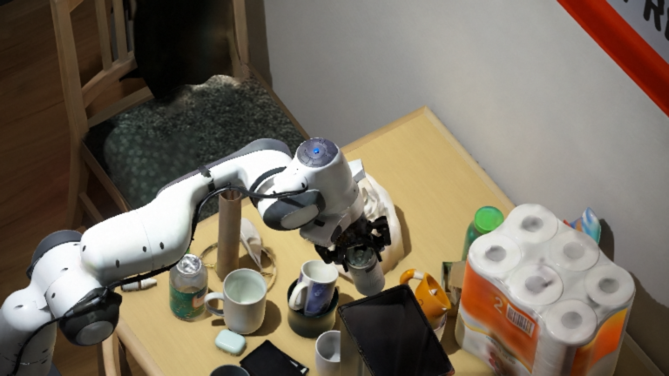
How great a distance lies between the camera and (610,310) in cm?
473.6

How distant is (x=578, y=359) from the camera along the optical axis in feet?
15.552

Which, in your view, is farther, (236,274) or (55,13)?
(55,13)

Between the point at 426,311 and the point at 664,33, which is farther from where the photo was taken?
the point at 426,311

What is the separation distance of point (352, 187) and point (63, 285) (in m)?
0.535

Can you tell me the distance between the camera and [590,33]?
4.661 metres

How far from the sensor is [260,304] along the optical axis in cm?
493.2

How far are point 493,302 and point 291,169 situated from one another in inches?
30.11

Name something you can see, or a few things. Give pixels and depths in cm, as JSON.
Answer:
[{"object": "mug", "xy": [238, 318], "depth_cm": 495.6}]

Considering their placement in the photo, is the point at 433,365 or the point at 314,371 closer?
the point at 433,365

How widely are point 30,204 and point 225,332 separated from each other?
129.6cm

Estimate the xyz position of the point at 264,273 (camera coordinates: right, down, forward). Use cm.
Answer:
(-14.7, 17.9, 509.4)

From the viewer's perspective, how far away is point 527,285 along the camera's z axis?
4764 mm

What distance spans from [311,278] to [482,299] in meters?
0.372

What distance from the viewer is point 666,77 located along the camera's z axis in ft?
14.736

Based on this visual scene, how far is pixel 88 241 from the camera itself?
4155 mm

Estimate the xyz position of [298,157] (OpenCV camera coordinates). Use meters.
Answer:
(-0.063, -0.054, 4.216)

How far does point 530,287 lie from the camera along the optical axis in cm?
476.1
